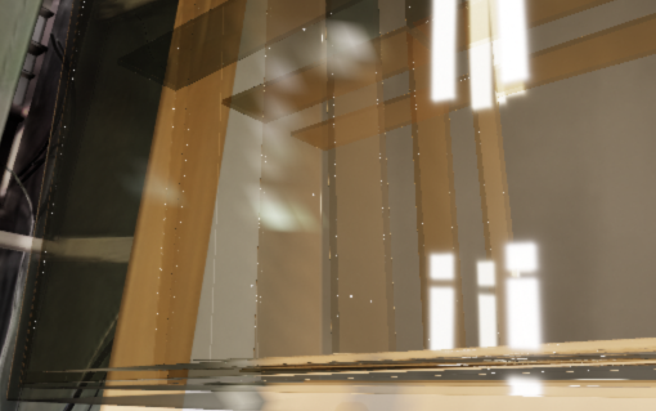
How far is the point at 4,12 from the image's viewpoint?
4.989 feet

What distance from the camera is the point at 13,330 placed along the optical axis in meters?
1.605

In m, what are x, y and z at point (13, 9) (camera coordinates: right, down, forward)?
(-0.835, -0.521, 1.538)

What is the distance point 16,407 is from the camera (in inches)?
59.24

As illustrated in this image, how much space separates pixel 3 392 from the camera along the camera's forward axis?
1.549 meters

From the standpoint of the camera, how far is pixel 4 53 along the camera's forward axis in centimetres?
151.5

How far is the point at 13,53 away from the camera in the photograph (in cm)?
153.3

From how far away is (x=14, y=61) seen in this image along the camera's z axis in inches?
60.40

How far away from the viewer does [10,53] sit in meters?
1.528

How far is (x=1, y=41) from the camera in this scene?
151.2cm
